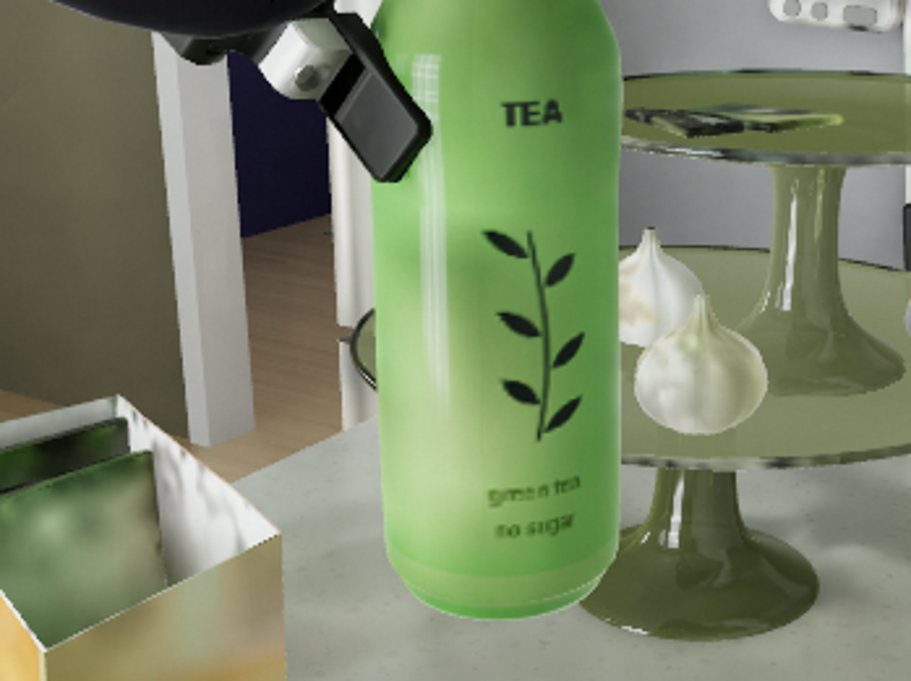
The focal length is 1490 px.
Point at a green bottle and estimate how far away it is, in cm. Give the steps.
Position in the image: (512, 350)
Edge pixels: (373, 257), (618, 257)
Span in pixels = 618 - 373 = 245 px
Real span ≈ 6.3 cm
Depth = focal length · real span / span in pixels = 1490 · 6.3 / 245 = 38.3 cm
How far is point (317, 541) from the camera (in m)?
0.719
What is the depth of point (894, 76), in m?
0.689
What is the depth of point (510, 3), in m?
0.346
